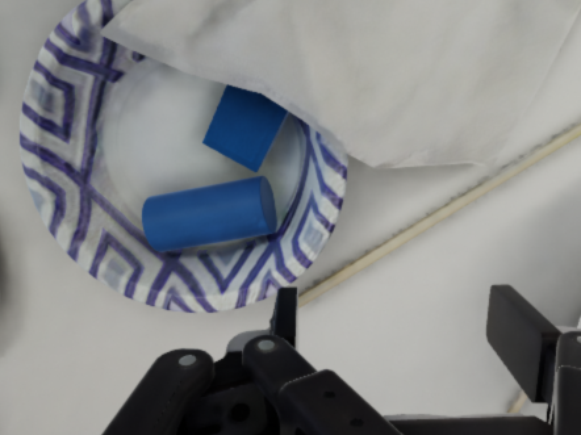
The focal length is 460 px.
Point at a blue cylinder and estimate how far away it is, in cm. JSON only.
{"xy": [167, 217], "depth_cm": 22.1}
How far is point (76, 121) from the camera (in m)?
0.219
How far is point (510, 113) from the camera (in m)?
0.221
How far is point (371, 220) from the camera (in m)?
0.246
